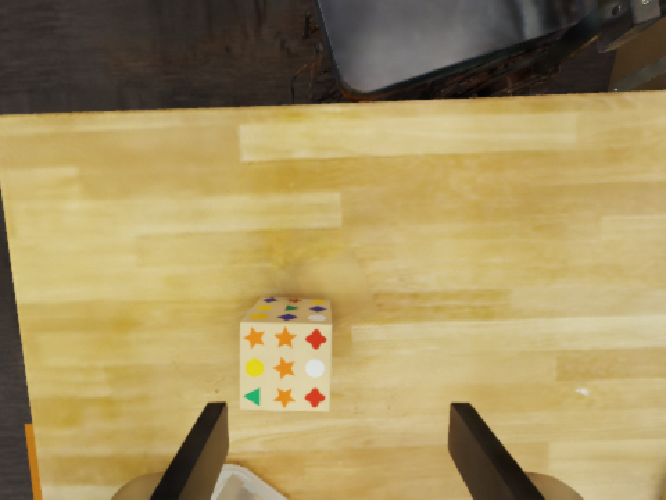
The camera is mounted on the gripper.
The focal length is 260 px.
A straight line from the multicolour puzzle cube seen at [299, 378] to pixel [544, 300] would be 21 centimeters long.
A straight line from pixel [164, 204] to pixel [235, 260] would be 7 centimeters long.
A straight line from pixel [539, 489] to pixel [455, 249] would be 16 centimeters long.
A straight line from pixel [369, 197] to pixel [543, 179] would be 14 centimeters long.
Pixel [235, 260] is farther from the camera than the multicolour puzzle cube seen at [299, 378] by 5 centimeters.
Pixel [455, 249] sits 22 centimeters from the camera.
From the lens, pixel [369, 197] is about 21 centimeters away.
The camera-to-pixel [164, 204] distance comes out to 21 centimeters.
